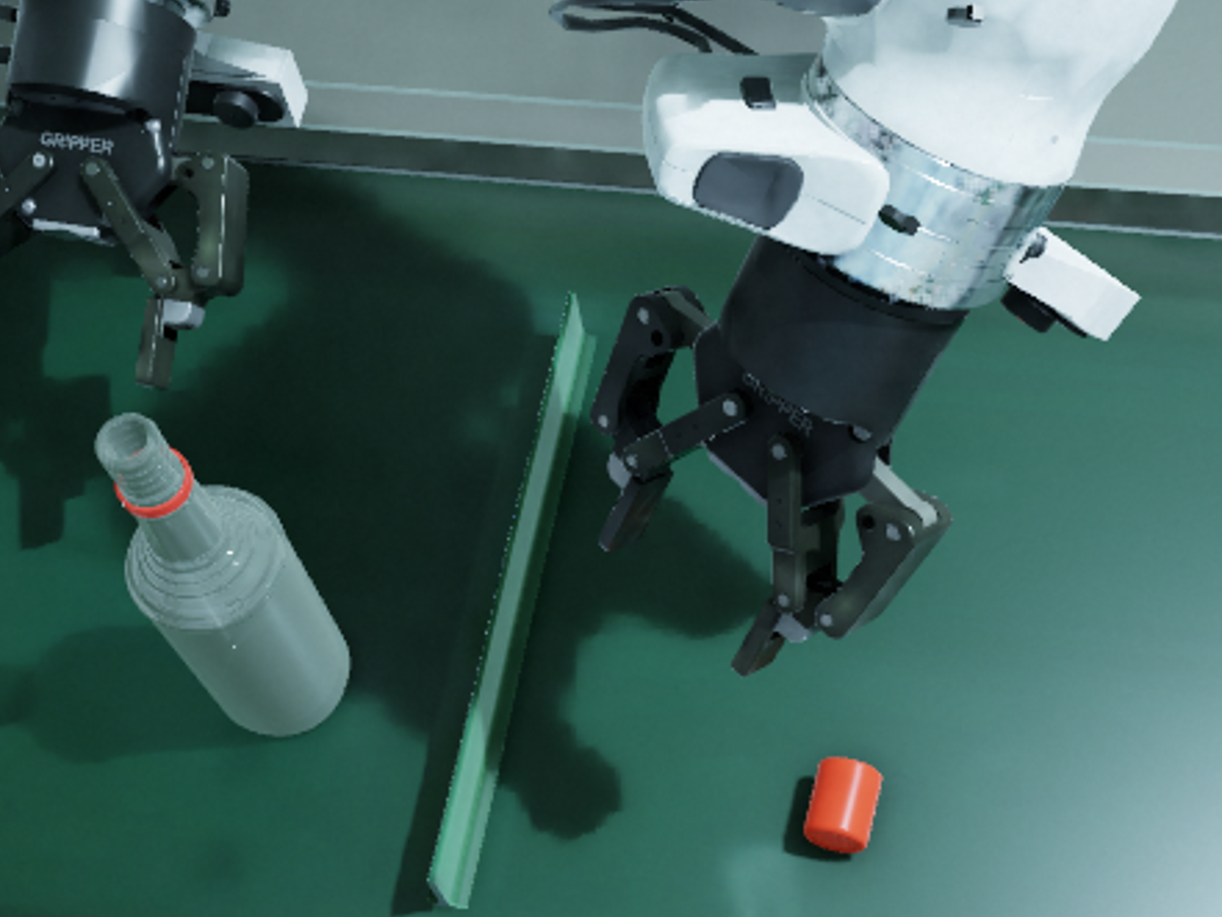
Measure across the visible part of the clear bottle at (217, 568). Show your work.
True span ≈ 6.8 cm
Endpoints: (152, 623), (279, 518)
Span in pixels = √((279 − 152)² + (623 − 518)²) = 165 px
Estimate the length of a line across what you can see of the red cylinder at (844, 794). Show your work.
True span ≈ 4.2 cm
Endpoints: (832, 849), (853, 759)
Span in pixels = √((853 − 832)² + (849 − 759)²) = 92 px
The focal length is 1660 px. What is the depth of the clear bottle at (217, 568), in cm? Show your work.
Depth = focal length × true span / span in pixels = 1660 × 6.8 / 165 = 68.4 cm
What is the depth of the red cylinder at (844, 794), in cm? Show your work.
Depth = focal length × true span / span in pixels = 1660 × 4.2 / 92 = 75.8 cm
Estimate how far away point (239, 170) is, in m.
0.726
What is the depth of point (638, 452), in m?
0.631
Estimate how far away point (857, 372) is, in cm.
54.1
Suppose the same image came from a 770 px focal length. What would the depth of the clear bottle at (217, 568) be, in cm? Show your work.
Depth = focal length × true span / span in pixels = 770 × 6.8 / 165 = 31.7 cm
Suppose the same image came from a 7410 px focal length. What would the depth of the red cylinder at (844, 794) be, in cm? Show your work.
Depth = focal length × true span / span in pixels = 7410 × 4.2 / 92 = 338.3 cm
